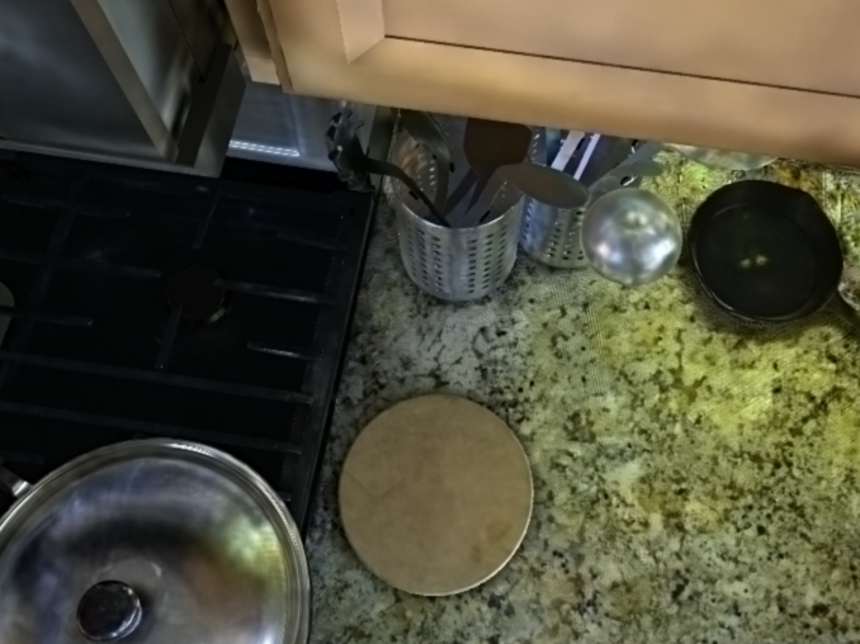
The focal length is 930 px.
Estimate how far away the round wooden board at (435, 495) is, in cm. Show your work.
True size: about 17.9 cm
Opposite edges: (435, 394), (435, 595)
Size in pixels = 595 - 394 = 201 px
Depth = focal length * true size / size in pixels = 930 * 17.9 / 201 = 82.8 cm
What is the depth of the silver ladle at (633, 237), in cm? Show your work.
True size: about 8.0 cm
Opposite edges: (585, 217), (678, 256)
Size in pixels = sqrt((678 - 585)^2 + (256 - 217)^2) = 101 px
Depth = focal length * true size / size in pixels = 930 * 8.0 / 101 = 73.7 cm
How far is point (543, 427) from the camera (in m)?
0.893
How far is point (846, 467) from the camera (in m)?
0.886
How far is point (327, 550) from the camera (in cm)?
84.0
